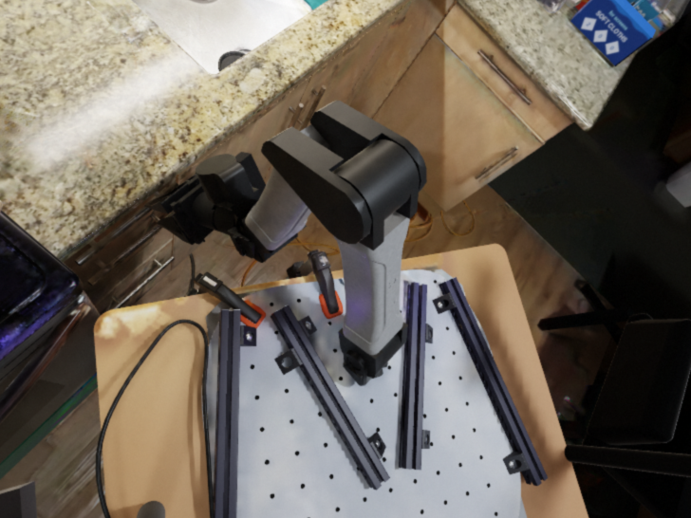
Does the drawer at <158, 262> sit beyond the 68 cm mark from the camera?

Yes

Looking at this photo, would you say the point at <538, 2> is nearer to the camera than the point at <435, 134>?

Yes

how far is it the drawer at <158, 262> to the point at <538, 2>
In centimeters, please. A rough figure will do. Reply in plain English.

The Euclidean distance from the drawer at <158, 262> to the point at <538, 2> measures 126 cm.

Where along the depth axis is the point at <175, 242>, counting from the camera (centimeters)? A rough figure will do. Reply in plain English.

Relative to the camera, the point at <175, 242> sits at a depth of 114 cm.

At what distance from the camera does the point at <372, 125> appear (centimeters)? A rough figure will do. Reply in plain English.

In this image, the depth of the point at <372, 125> is roughly 40 cm.

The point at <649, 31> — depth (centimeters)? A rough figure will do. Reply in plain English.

The camera is separated from the point at <649, 31> by 120 cm.

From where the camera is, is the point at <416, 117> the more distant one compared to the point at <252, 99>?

Yes

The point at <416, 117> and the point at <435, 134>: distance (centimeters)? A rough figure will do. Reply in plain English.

The direct distance between the point at <416, 117> and the point at <435, 134> works out to 9 cm.

